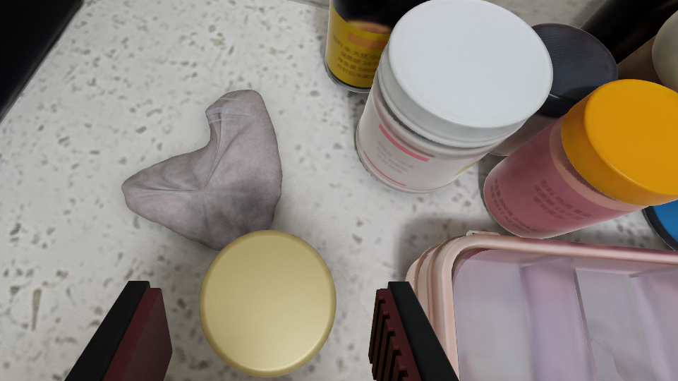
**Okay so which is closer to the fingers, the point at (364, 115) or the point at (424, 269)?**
The point at (424, 269).

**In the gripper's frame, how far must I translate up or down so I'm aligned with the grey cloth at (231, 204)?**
0.071 meters down.

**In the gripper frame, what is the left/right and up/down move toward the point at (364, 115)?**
0.061 meters right; 0.014 meters down.

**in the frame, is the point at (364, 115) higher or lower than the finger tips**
Higher.

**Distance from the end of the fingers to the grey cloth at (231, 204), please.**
Approx. 0.185 meters.

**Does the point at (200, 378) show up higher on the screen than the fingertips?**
No.

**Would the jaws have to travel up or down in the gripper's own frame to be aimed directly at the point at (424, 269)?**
Down.

